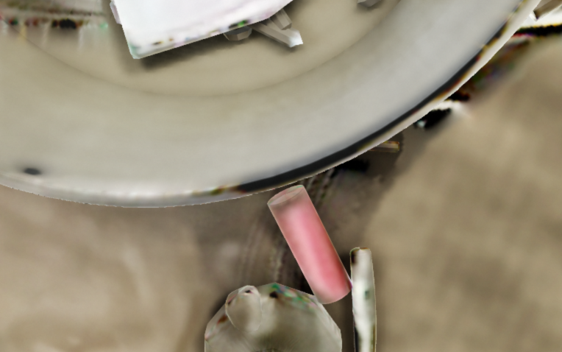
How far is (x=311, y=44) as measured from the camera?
14.7cm

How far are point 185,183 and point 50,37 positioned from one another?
6.3 centimetres

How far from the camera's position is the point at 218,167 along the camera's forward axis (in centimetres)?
11.1

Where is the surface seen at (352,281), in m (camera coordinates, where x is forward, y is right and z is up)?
(0.157, 0.017, -0.025)

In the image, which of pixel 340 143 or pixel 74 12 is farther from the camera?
pixel 74 12

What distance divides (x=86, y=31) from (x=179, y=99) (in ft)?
0.082

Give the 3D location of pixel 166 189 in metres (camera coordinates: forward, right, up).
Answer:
(0.104, -0.018, -0.002)

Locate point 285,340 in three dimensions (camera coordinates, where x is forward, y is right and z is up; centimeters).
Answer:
(15.4, 0.1, -3.8)

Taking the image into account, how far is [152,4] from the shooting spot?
0.136 metres

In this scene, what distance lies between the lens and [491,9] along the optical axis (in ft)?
0.334

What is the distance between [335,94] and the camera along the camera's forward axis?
0.420 feet

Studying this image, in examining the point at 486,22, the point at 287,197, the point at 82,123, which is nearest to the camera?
the point at 486,22

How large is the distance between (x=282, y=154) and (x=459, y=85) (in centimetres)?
3.0

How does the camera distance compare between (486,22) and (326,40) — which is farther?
(326,40)

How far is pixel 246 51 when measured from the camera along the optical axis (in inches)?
5.81

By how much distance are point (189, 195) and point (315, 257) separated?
0.187ft

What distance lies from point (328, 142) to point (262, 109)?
36mm

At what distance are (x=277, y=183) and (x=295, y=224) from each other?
50mm

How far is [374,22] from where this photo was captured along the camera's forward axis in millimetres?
144

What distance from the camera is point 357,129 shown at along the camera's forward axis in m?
0.104

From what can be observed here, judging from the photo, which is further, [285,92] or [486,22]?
[285,92]

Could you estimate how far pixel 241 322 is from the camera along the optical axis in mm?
153

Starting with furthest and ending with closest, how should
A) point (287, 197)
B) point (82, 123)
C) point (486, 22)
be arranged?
point (287, 197) > point (82, 123) > point (486, 22)
